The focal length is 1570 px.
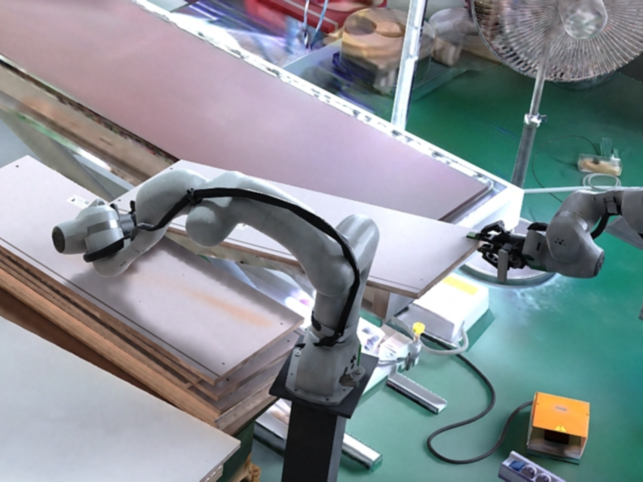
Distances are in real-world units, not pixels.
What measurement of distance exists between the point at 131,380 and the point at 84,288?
0.880 ft

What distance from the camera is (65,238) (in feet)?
12.94

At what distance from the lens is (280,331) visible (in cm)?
398.6

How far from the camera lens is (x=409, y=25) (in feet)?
18.57

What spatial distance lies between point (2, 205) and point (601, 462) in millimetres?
2103

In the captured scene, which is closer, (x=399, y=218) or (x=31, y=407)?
(x=31, y=407)

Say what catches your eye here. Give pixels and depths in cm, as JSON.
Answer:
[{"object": "orange foot pedal", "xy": [550, 440], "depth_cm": 506.8}, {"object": "board", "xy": [199, 324], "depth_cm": 397.2}]

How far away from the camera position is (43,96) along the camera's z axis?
197.53 inches

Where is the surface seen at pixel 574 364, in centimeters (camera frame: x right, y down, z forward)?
(88.0, 42.9, 546.5)

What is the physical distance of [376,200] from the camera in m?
4.59

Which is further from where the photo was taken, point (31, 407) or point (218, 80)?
point (218, 80)

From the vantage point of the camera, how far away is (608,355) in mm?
5528

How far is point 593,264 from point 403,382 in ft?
5.07

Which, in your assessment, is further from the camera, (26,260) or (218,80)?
(218,80)

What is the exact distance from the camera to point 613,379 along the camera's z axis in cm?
541.9

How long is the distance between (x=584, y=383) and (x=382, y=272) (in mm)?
1745

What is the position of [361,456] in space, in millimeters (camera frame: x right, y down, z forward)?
(125, 674, 4907)

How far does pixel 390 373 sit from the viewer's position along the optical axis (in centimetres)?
524.8
